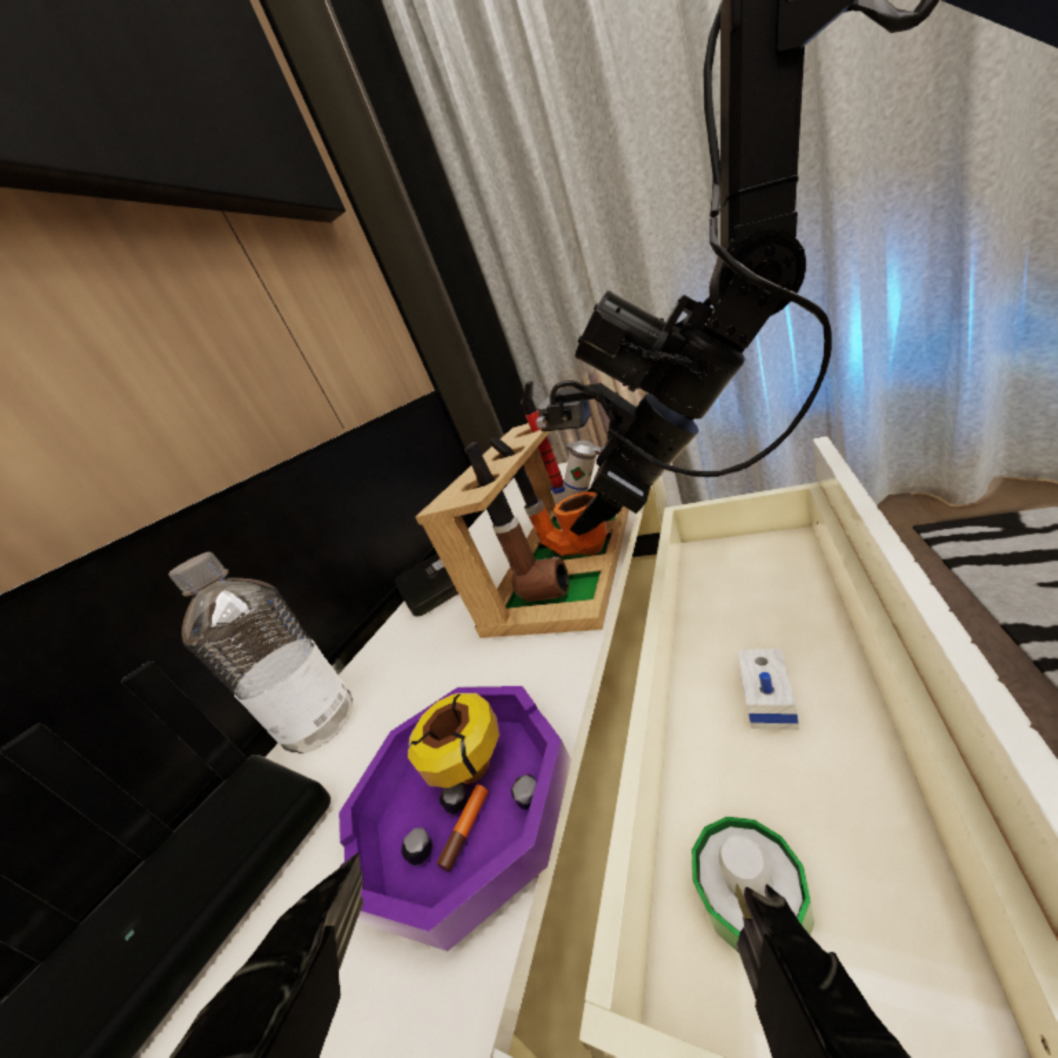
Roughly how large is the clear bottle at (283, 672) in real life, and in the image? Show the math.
True size ≈ 16.3 cm
Edge pixels: (200, 587), (340, 730)
Size in pixels = sqrt((340 - 200)^2 + (730 - 587)^2) = 200 px
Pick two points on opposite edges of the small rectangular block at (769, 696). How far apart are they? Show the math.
True size ≈ 6.9 cm
Edge pixels: (761, 648), (775, 728)
Size in pixels = sqrt((775 - 761)^2 + (728 - 648)^2) = 81 px
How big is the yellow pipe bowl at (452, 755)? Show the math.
True size ≈ 5.4 cm
Edge pixels: (431, 708), (482, 775)
Size in pixels = sqrt((482 - 431)^2 + (775 - 708)^2) = 84 px
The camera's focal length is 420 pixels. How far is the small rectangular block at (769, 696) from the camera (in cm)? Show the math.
Distance from the camera = focal length * true size / size in pixels = 420 * 6.9 / 81 = 35.8 cm
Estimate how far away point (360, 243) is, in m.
0.68
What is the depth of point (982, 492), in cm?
93.5
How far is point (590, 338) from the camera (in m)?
0.33
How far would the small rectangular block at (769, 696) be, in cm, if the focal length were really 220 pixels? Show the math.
Distance from the camera = focal length * true size / size in pixels = 220 * 6.9 / 81 = 18.7 cm
